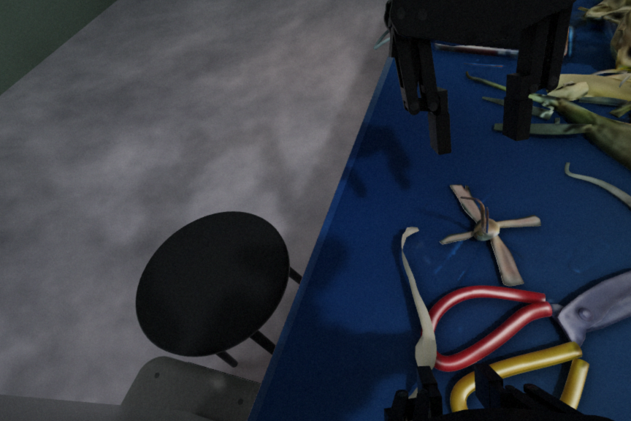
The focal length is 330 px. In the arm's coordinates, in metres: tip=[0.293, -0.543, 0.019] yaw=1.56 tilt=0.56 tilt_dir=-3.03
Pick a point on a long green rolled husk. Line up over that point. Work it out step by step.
Long green rolled husk: pixel (627, 146)
Going straight down, the gripper lands at: (440, 395)
Gap right in the image ≈ 0.216 m
Gap up in the image ≈ 0.209 m
Image right, in the arm's axes = (cos(yaw), sin(yaw)) = (cos(1.56), sin(1.56)) = (0.011, 1.000)
Image up, in the arm's axes = (-sin(yaw), cos(yaw)) = (-1.000, 0.011)
Move = gap right × image right + gap up × image up = 0.216 × (0.011, 1.000) + 0.209 × (-1.000, 0.011) = (-0.207, 0.218) m
Target = tip + move = (0.293, -0.543) + (-0.207, 0.218) = (0.086, -0.325) m
Distance to move = √((-0.207)² + 0.218²) = 0.301 m
Lined up to begin with (within 0.02 m)? 0.301 ≥ 0.02, so no
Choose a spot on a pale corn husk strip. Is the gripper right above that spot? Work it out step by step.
Pale corn husk strip: pixel (428, 358)
Going straight down, the gripper lands at: (440, 395)
Gap right in the image ≈ -0.007 m
Gap up in the image ≈ 0.024 m
Image right, in the arm's axes = (cos(yaw), sin(yaw)) = (cos(1.56), sin(1.56)) = (0.011, 1.000)
Image up, in the arm's axes = (-sin(yaw), cos(yaw)) = (-1.000, 0.011)
Move = gap right × image right + gap up × image up = -0.007 × (0.011, 1.000) + 0.024 × (-1.000, 0.011) = (-0.024, -0.007) m
Target = tip + move = (0.293, -0.543) + (-0.024, -0.007) = (0.269, -0.550) m
Distance to move = √((-0.024)² + (-0.007)²) = 0.025 m
Lined up (within 0.02 m)? 0.025 ≥ 0.02, so no
